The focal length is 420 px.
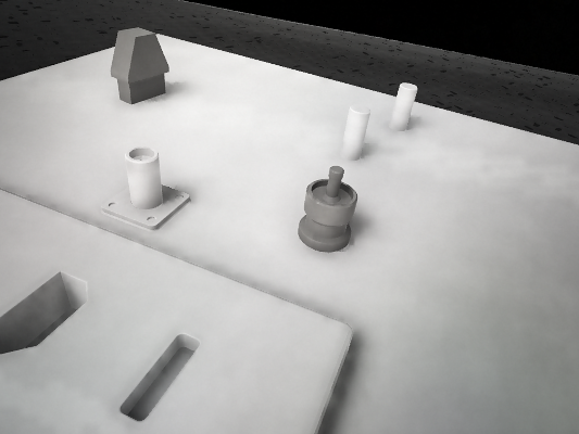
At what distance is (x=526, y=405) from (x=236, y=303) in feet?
0.205

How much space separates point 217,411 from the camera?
68 mm

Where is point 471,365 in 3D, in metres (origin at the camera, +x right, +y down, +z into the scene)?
(0.040, 0.032, 0.090)

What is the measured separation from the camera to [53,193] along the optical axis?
0.122 m

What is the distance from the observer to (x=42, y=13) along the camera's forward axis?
27.5 centimetres

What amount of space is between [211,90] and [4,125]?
0.265ft

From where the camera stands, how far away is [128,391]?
0.070 metres

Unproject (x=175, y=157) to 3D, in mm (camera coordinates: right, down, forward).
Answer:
(-38, -20, 145)

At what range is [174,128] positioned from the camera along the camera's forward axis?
0.529ft

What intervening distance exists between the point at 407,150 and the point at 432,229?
0.169 feet

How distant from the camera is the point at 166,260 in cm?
9.4

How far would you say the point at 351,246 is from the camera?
11.7cm

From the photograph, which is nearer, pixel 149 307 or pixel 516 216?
pixel 149 307

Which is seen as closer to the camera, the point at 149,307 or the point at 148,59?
the point at 149,307

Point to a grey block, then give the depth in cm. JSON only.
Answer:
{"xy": [136, 61], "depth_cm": 16.5}

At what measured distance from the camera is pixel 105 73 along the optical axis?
196 millimetres

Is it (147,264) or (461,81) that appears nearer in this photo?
(147,264)
